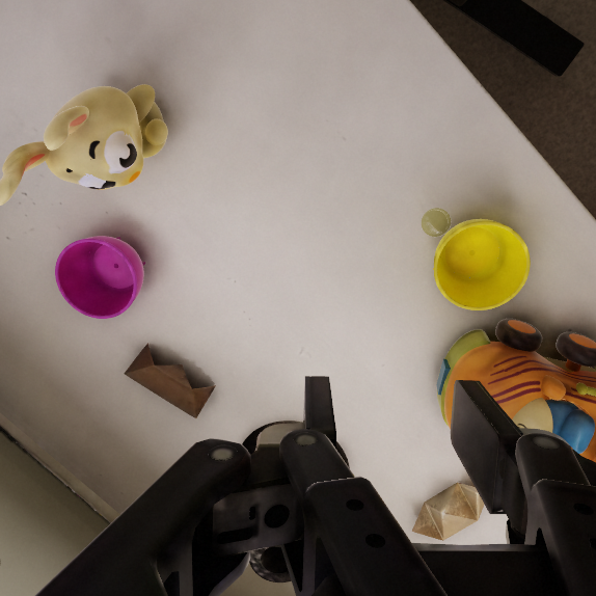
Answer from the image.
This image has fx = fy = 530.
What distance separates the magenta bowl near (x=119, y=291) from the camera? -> approximately 40.4 centimeters
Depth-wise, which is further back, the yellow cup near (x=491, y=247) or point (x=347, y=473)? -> the yellow cup near (x=491, y=247)
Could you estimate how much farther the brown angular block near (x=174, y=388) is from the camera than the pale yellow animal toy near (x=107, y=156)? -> approximately 12.9 centimeters
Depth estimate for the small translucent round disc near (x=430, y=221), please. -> approximately 35.2 centimeters
